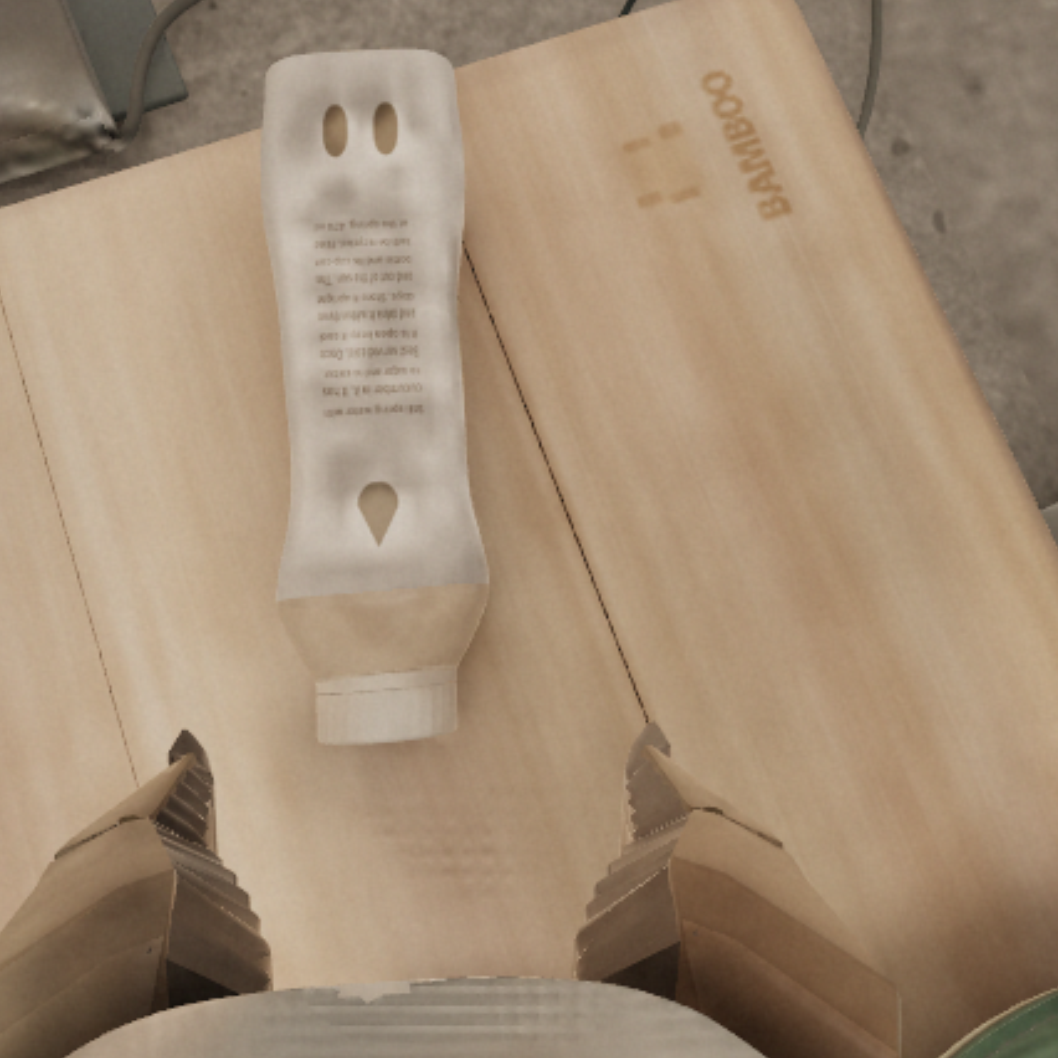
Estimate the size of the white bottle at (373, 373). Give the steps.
Real size: about 17.7 cm
Edge pixels: (362, 49), (385, 672)
Size in the image = sqrt((385 - 362)^2 + (672 - 49)^2) = 623 px
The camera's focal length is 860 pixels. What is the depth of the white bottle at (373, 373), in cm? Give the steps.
Depth = focal length * real size / size in the image = 860 * 17.7 / 623 = 24.4 cm
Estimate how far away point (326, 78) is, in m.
0.246
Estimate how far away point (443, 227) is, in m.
0.241
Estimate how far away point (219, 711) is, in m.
0.272
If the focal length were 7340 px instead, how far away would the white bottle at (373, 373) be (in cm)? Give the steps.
Depth = focal length * real size / size in the image = 7340 * 17.7 / 623 = 208.5 cm
